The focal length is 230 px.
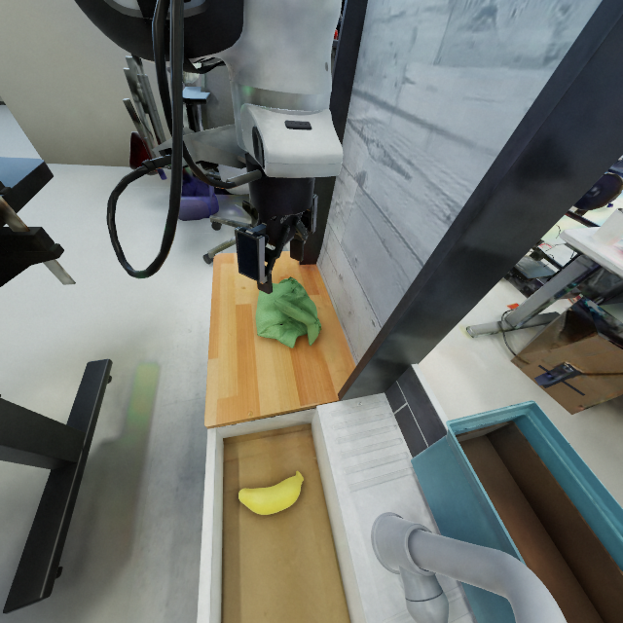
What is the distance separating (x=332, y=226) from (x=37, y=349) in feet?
4.170

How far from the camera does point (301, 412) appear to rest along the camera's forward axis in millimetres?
360

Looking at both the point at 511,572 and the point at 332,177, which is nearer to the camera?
the point at 511,572

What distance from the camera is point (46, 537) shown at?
1.789 feet

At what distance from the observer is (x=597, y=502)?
179 millimetres

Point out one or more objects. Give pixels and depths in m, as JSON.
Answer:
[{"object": "gray faucet", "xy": [465, 568], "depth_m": 0.152}, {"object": "green towel", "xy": [274, 321], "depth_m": 0.420}, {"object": "tap lever", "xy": [432, 611], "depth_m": 0.195}, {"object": "yellow banana", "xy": [254, 498], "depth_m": 0.323}]

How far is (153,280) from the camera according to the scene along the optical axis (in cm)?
124.4

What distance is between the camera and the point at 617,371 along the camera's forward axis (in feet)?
3.327

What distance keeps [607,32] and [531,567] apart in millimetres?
336

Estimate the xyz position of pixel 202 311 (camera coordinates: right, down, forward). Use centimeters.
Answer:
(-54.1, -0.2, 115.4)

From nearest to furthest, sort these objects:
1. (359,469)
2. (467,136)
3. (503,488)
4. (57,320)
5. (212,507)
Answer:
(467,136)
(503,488)
(212,507)
(359,469)
(57,320)

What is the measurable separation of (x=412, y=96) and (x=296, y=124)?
14.0 cm

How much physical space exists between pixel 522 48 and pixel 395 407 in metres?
0.373

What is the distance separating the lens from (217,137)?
0.237 meters

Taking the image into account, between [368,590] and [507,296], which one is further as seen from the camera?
[507,296]

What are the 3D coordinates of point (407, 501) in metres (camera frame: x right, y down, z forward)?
(0.121, 0.240, 0.292)

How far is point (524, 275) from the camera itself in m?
1.495

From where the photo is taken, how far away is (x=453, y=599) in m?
0.244
